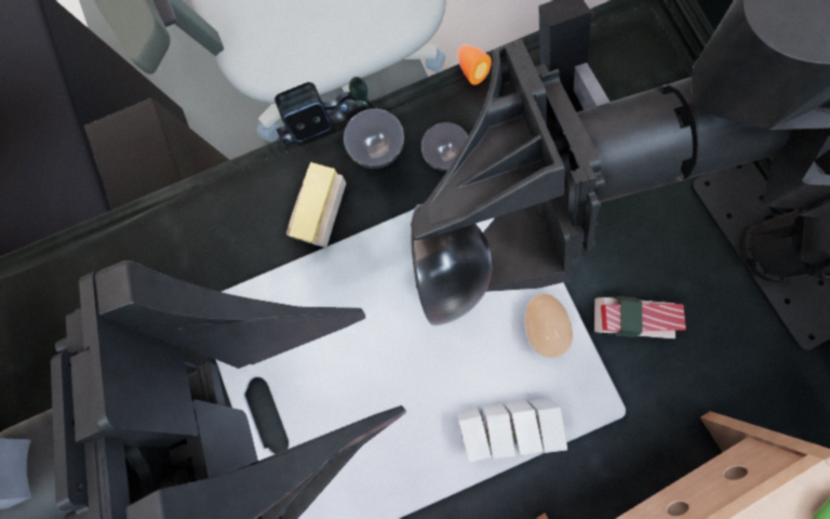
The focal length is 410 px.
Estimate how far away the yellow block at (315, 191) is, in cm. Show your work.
Physical size ≈ 7.9 cm
Opposite edges: (301, 239), (324, 165)
Size in pixels = √((324 − 301)² + (239 − 165)²) = 77 px
Distance = focal length × physical size / size in pixels = 410 × 7.9 / 77 = 42.1 cm
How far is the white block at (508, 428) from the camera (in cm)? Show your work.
Physical size ≈ 9.1 cm
Opposite edges: (461, 435), (562, 422)
Size in pixels = √((562 − 461)² + (435 − 422)²) = 102 px
Distance = focal length × physical size / size in pixels = 410 × 9.1 / 102 = 36.6 cm
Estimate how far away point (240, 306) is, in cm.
19.0
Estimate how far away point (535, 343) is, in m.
0.380
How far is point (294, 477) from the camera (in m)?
0.158
